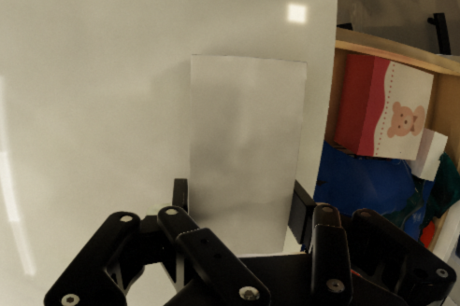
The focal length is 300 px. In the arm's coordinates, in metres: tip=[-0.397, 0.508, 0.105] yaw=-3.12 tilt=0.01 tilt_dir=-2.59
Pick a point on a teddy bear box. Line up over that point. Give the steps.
Teddy bear box: at (369, 95)
Going straight down, the gripper lands at: (226, 171)
Error right in the image ~ 0.199 m
Error up in the image ~ 0.052 m
Image right, in the arm's axes = (cos(yaw), sin(yaw)) = (cos(-3.12), sin(-3.12)) = (-1.000, -0.022)
Image up, in the arm's axes = (-sin(yaw), cos(yaw)) = (0.022, -1.000)
Move = error right * image right + error up * image up = 0.199 * (-1.000, -0.022) + 0.052 * (0.022, -1.000) = (-0.198, -0.056) m
Target = tip + move = (-0.397, 0.508) + (-0.198, -0.056) = (-0.595, 0.452) m
Distance to move = sqrt((-0.198)**2 + (-0.056)**2) = 0.206 m
Lined up already (within 0.02 m)? 0.206 >= 0.02, so no
